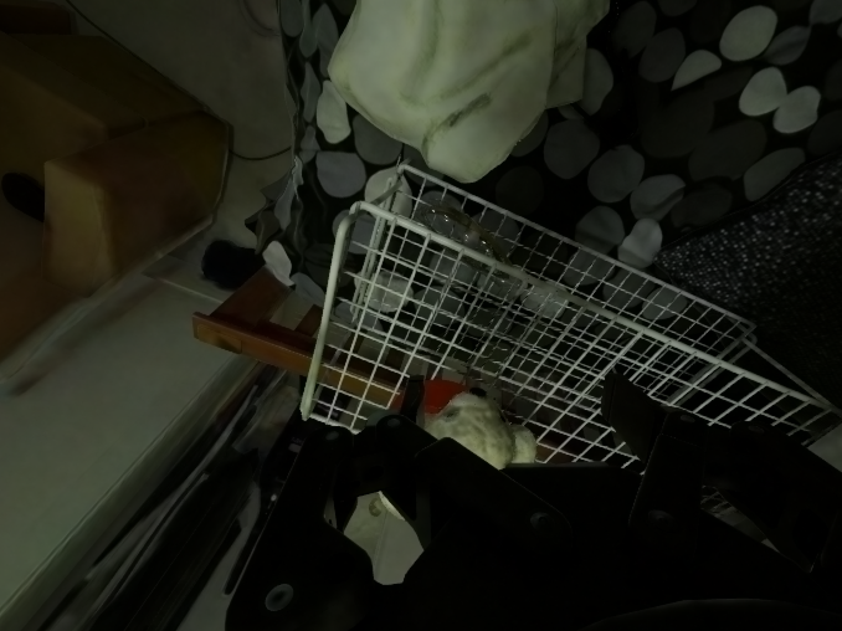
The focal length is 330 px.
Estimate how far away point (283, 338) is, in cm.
66.2
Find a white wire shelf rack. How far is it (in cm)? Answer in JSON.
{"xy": [466, 194], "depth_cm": 40.4}
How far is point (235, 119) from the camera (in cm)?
122.6
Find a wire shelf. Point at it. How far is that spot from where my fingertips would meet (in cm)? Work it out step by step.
Where the fingertips would meet: at (510, 381), depth ~ 17.0 cm
Wire shelf: at (340, 242), depth ~ 23.2 cm
Ahead = object depth - fingertip depth = 23.2 - 17.0 = 6.2 cm
Right of the fingertips ~ -10.8 cm
Down from the fingertips ~ -8.6 cm
Distance = sqrt(ahead**2 + right**2 + down**2) = sqrt(6.2**2 + (-10.8)**2 + (-8.6)**2) = 15.1 cm
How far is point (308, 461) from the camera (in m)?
0.091
